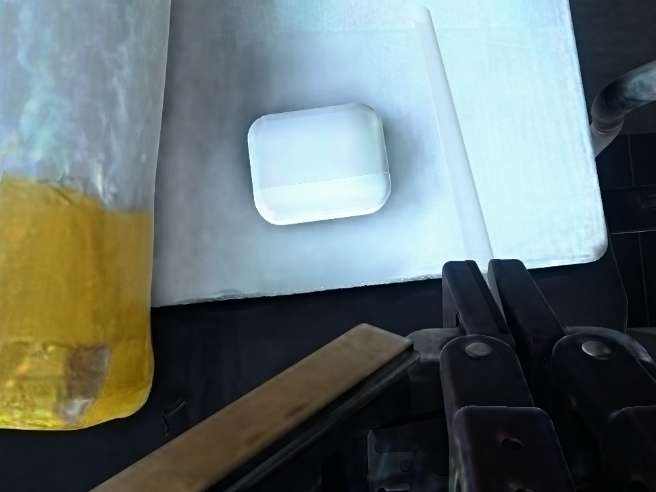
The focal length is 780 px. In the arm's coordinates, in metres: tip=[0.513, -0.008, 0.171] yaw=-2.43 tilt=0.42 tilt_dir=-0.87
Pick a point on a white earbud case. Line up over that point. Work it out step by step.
White earbud case: at (323, 176)
Where the gripper would land: (407, 295)
Error right in the image ≈ -0.033 m
Error up in the image ≈ 0.046 m
Image right, in the arm's axes = (cos(yaw), sin(yaw)) = (cos(-2.43), sin(-2.43)) = (-0.757, -0.653)
Image up, in the arm's axes = (-sin(yaw), cos(yaw)) = (0.653, -0.757)
Move = error right * image right + error up * image up = -0.033 * (-0.757, -0.653) + 0.046 * (0.653, -0.757) = (0.055, -0.013) m
New position = tip + move = (0.513, -0.008) + (0.055, -0.013) = (0.568, -0.021) m
Length of the move = sqrt(0.055^2 + (-0.013)^2) = 0.057 m
Lined up already (within 0.02 m)? 0.057 >= 0.02, so no
